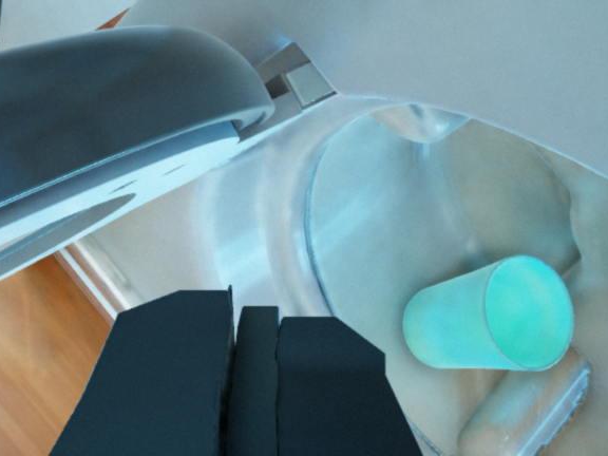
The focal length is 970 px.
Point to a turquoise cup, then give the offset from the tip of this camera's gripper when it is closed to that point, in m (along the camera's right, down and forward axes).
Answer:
[485, 324], offset (0.081, 0.024, 0.285)

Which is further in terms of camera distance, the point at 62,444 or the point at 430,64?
the point at 430,64

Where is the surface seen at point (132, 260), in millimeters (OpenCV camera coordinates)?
(-78, 15, 438)

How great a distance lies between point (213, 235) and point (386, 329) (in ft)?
0.364

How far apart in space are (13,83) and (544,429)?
35.2cm

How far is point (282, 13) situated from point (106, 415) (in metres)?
0.190

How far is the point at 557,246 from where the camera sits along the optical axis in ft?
1.455

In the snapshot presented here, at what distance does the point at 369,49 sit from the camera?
0.244 metres

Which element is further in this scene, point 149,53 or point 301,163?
point 301,163

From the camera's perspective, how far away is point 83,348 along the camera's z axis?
486mm

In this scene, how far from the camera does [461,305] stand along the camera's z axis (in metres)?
0.411

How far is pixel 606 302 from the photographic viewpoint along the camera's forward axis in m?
0.420

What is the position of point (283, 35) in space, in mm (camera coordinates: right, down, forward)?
(-6, -53, 264)

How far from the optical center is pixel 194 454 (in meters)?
0.079

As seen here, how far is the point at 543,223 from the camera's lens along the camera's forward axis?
441 millimetres

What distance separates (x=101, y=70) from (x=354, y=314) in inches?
11.54

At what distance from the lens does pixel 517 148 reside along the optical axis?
0.422 m

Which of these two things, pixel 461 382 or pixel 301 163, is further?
pixel 461 382
